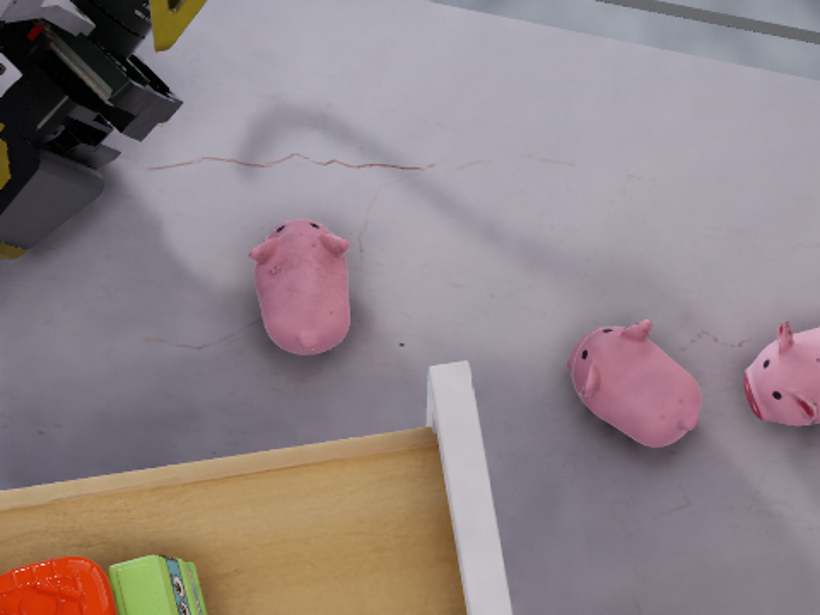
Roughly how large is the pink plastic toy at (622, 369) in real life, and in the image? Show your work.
Real size ≈ 4.6 cm
Opposite edges: (593, 329), (675, 440)
Size in pixels = sqrt((675 - 593)^2 + (440 - 329)^2) = 138 px
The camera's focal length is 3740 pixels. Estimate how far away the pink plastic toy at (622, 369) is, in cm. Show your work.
Distance from the camera = focal length * real size / size in pixels = 3740 * 4.6 / 138 = 124.7 cm
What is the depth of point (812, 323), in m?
1.28
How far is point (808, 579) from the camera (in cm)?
124.9
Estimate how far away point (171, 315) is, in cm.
127.2
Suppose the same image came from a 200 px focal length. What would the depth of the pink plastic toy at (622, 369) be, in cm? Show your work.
Distance from the camera = focal length * real size / size in pixels = 200 * 4.6 / 138 = 6.7 cm
